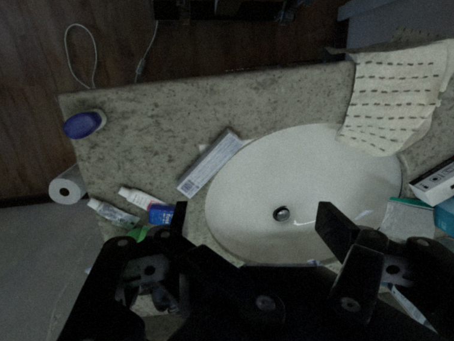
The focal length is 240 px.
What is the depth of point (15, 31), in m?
1.089
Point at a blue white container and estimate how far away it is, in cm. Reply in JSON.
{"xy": [77, 123], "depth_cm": 36.8}
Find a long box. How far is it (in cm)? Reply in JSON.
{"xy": [188, 182], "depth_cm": 43.9}
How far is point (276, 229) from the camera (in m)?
0.690
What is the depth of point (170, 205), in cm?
49.0
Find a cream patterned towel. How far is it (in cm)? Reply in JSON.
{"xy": [407, 61], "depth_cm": 39.3}
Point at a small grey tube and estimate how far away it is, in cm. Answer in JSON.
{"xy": [127, 223], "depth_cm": 49.6}
